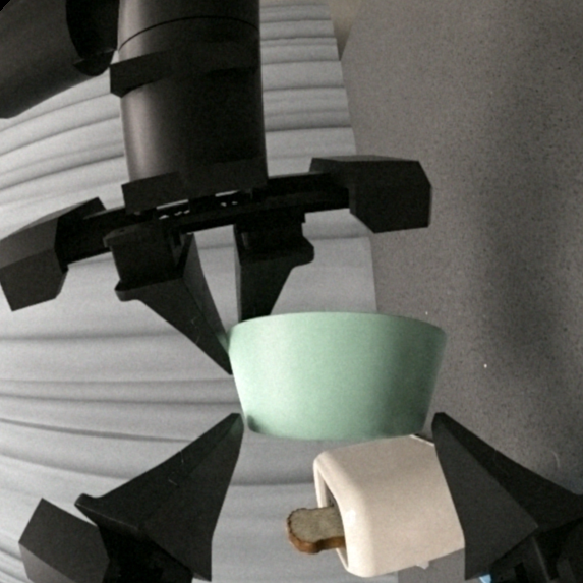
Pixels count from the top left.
**Are the gripper fingertips closer than 12 centimeters to the bread slice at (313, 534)? Write 1 for yes and 0 for no.**
0

**Relative move from jaws to point (546, 51)? Tell me briefly.**
Should be 17.7 centimeters right, 22.3 centimeters up and 13.9 centimeters forward.

**Distance between end-effector fingertips and point (580, 450)? Tell me briefly.**
My estimate: 20.5 centimeters.

